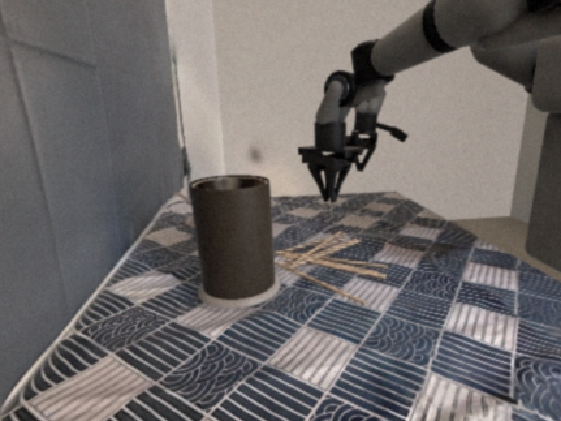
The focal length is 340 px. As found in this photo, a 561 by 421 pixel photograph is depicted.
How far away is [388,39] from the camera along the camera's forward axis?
45.1 centimetres

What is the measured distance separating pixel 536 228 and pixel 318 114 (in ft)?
1.53

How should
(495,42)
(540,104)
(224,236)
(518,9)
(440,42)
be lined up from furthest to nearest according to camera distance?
(540,104), (224,236), (440,42), (495,42), (518,9)

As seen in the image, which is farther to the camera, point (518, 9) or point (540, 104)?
point (540, 104)

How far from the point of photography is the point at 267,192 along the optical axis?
47.5 cm

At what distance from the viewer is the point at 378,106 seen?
0.84 metres

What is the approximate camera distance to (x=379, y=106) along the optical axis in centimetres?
84.4

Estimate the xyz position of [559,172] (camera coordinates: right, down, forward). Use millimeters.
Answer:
(484, -66, 549)

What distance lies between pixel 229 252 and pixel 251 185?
11.9cm

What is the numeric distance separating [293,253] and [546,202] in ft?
1.55

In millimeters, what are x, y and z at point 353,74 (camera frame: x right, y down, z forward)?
(120, -222, 553)

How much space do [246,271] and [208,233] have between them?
71mm

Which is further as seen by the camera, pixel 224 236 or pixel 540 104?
pixel 540 104

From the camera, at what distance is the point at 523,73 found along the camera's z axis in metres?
0.60

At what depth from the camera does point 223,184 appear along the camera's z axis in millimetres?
537

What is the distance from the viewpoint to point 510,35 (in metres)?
0.32

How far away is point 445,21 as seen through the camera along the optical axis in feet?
1.15

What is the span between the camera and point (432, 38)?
0.38 metres

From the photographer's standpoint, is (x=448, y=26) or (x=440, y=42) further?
(x=440, y=42)

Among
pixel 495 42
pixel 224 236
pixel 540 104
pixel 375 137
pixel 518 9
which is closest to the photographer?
pixel 518 9

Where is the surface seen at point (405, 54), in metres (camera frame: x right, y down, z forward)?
(0.162, -0.203, 0.430)

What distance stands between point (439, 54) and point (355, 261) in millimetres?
345
